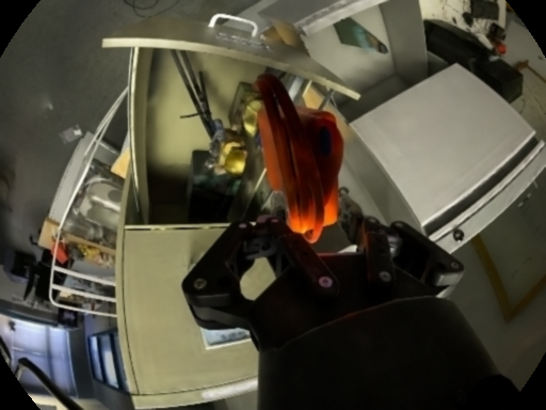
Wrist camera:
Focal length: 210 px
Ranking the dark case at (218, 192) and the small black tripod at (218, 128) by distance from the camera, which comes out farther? the dark case
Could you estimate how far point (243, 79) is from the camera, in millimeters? about 485 millimeters
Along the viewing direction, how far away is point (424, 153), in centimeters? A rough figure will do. about 32 centimeters
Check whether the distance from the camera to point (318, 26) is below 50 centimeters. yes
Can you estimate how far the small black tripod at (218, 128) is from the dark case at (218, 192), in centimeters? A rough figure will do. about 28 centimeters
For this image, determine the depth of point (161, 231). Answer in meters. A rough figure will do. about 0.38 meters
